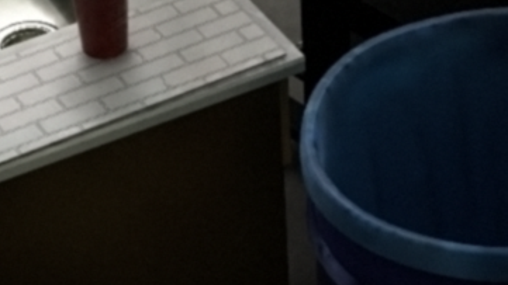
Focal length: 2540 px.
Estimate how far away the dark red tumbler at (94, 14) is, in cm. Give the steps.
Actual span ≈ 7.5 cm
Endpoints: (76, 17), (127, 11)
Span in the image = √((127 − 76)² + (17 − 11)²) = 51 px
Distance = focal length × actual span ÷ span in the image = 2540 × 7.5 ÷ 51 = 373.5 cm
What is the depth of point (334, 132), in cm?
370.8
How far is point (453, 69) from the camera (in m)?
3.80
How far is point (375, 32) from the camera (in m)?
4.77
